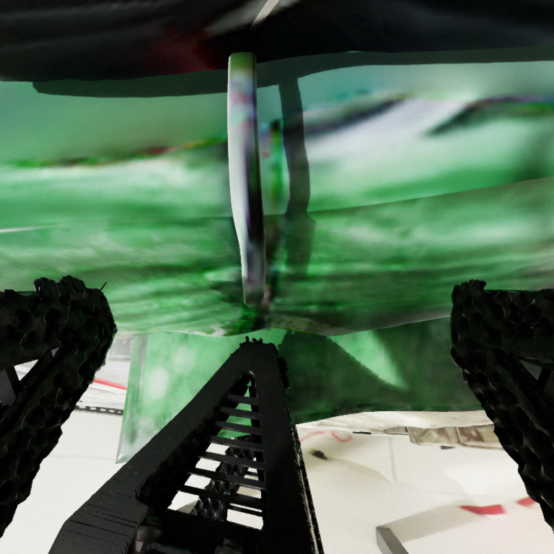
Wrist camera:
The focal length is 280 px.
Wrist camera up/down from the gripper's centerline toward the point at (154, 29) - up
tool tip to the point at (154, 29) along axis - 0.9 centimetres
end effector tip to the point at (322, 343) distance - 6.7 centimetres
